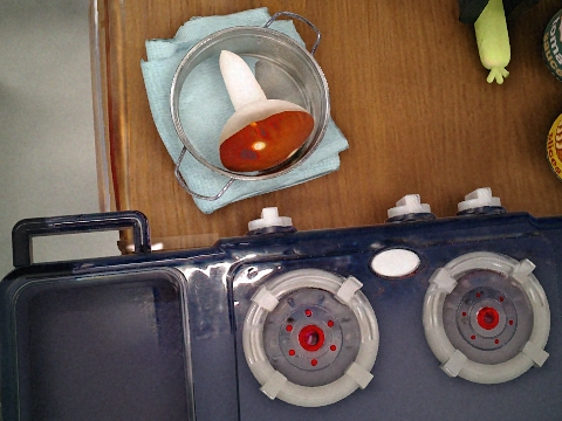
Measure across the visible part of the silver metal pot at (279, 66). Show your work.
Physical size: about 10.1 cm
Edges: (174, 128), (326, 81)
Apparent size = sqrt((326 - 174)^2 + (128 - 81)^2) = 159 px
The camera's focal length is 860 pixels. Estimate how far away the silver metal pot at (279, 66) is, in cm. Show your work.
Distance = focal length * physical size / apparent size = 860 * 10.1 / 159 = 54.6 cm
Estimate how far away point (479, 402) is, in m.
0.52
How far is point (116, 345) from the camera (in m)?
0.53
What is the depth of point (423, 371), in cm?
51.8
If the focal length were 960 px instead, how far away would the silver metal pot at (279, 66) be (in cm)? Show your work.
Distance = focal length * physical size / apparent size = 960 * 10.1 / 159 = 61.0 cm
